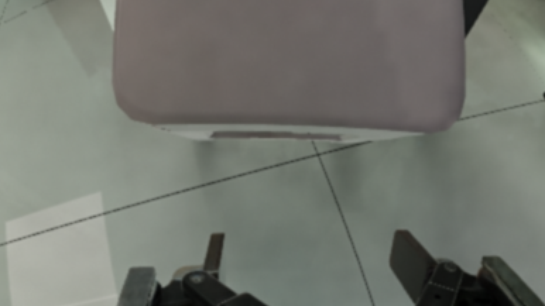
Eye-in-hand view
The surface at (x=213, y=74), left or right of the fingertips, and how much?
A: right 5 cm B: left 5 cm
B

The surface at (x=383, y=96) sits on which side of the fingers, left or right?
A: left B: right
B

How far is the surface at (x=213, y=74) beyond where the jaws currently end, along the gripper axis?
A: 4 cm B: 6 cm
B

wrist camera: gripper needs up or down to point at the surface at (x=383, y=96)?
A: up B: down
A

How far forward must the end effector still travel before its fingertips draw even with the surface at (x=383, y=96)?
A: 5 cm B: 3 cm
A

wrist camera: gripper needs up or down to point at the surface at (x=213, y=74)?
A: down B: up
B

